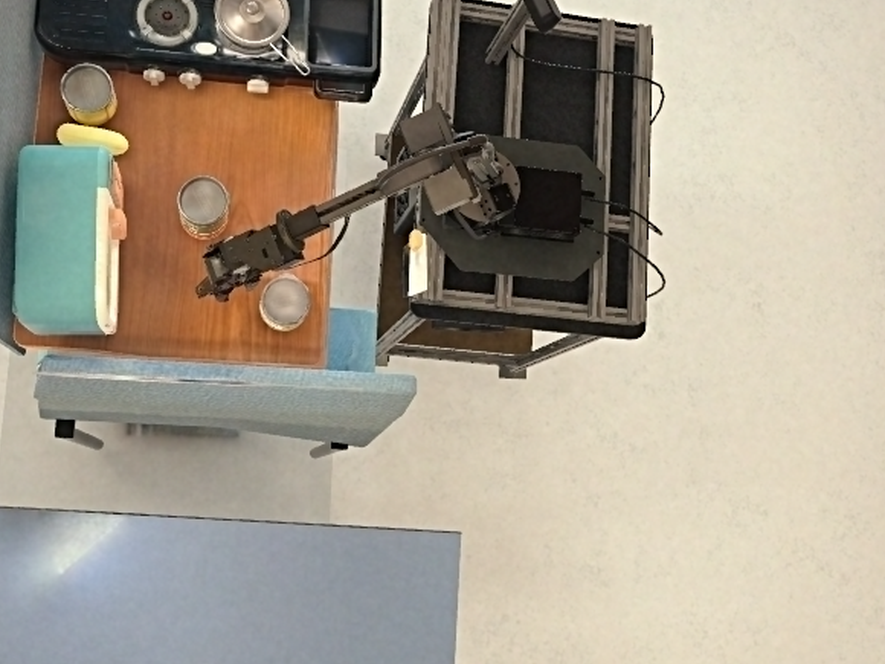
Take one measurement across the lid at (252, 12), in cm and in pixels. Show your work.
True size ≈ 9.9 cm
Endpoints: (215, 12), (289, 12)
Size in pixels = 289 - 215 = 74 px
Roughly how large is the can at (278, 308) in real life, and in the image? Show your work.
True size ≈ 7.4 cm
Endpoints: (265, 322), (304, 284)
Size in pixels = sqrt((304 - 265)^2 + (322 - 284)^2) = 54 px
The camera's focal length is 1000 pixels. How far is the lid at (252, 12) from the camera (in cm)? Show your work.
Depth = focal length * true size / size in pixels = 1000 * 9.9 / 74 = 133.8 cm
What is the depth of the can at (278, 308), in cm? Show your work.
Depth = focal length * true size / size in pixels = 1000 * 7.4 / 54 = 137.0 cm
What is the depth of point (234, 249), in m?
1.105
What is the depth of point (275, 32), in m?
1.347
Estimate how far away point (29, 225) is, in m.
1.170
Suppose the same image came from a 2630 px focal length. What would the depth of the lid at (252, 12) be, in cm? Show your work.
Depth = focal length * true size / size in pixels = 2630 * 9.9 / 74 = 351.9 cm
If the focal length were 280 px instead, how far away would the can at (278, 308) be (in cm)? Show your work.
Depth = focal length * true size / size in pixels = 280 * 7.4 / 54 = 38.4 cm
